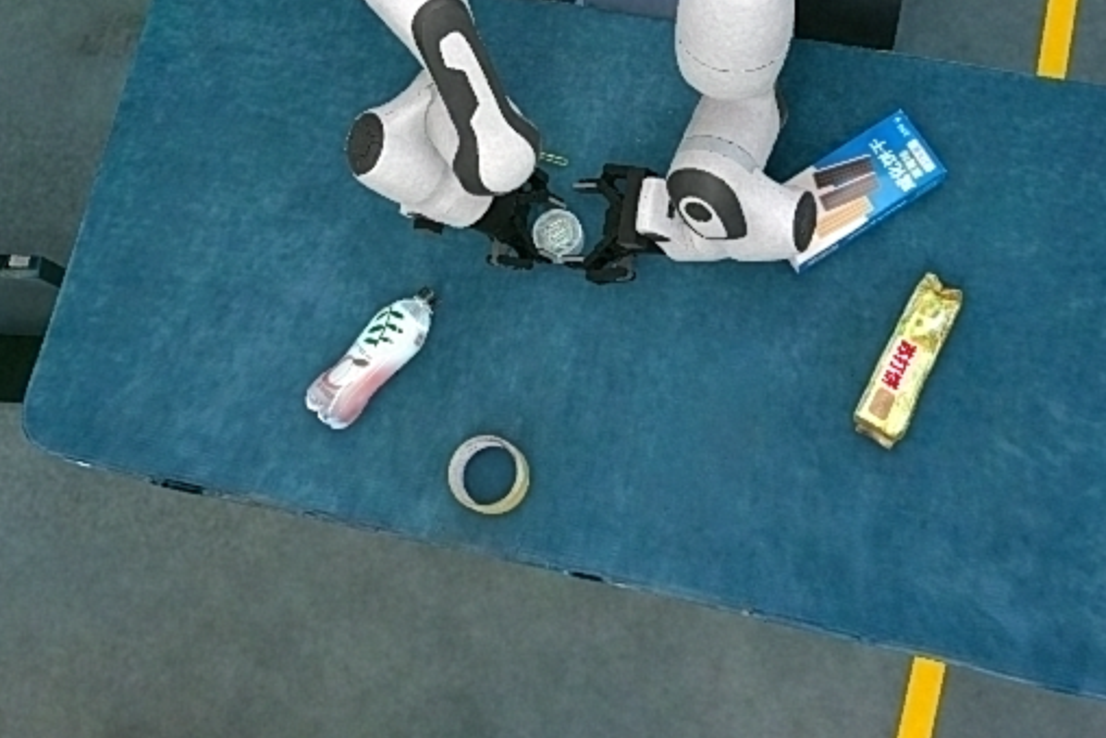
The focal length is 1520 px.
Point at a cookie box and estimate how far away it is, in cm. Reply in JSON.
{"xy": [841, 186], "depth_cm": 183.4}
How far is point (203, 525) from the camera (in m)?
2.702
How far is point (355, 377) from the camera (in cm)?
186.4
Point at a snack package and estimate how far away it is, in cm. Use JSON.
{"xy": [887, 406], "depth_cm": 176.7}
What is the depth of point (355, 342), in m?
1.884
